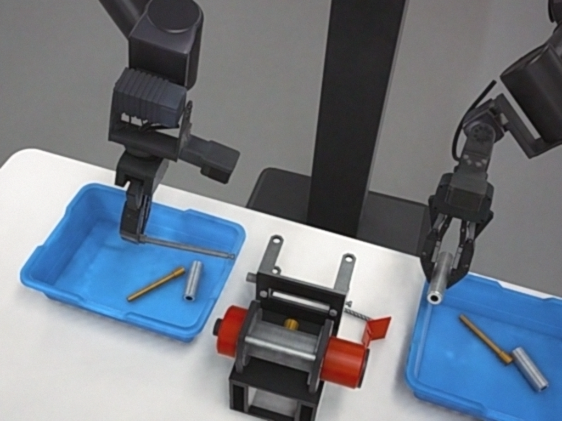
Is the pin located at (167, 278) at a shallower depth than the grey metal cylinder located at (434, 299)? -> Nope
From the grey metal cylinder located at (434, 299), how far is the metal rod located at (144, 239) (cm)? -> They're about 45.3 cm apart.
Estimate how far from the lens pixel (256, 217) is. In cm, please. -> 126.7 cm from the camera.
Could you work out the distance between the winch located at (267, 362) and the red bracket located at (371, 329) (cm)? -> The distance is about 19.0 cm.
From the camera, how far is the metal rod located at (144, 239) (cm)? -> I'd say 101.4 cm.
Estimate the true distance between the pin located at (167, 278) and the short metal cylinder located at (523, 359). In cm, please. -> I'd say 61.0 cm.
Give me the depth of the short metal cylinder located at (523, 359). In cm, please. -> About 106.0 cm.
